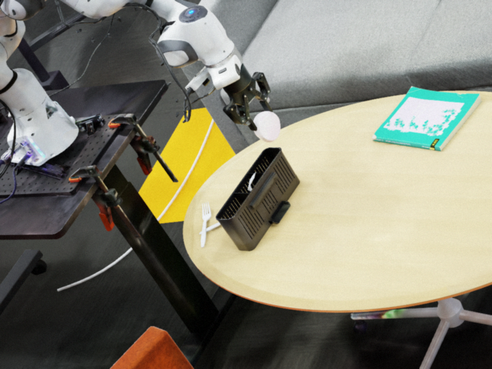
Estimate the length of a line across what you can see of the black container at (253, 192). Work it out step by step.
Real size ≈ 10.8 cm
Edge pixels: (239, 182), (274, 207)
Apparent size = √((274 − 239)² + (207 − 182)²) = 43 px
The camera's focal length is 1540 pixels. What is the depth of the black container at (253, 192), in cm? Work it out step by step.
Depth = focal length × real size ÷ apparent size = 1540 × 10.8 ÷ 43 = 386.8 cm
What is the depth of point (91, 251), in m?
5.25
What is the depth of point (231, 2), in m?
4.86
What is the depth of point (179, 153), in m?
5.45
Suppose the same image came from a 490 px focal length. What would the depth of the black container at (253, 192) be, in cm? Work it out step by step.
Depth = focal length × real size ÷ apparent size = 490 × 10.8 ÷ 43 = 123.1 cm
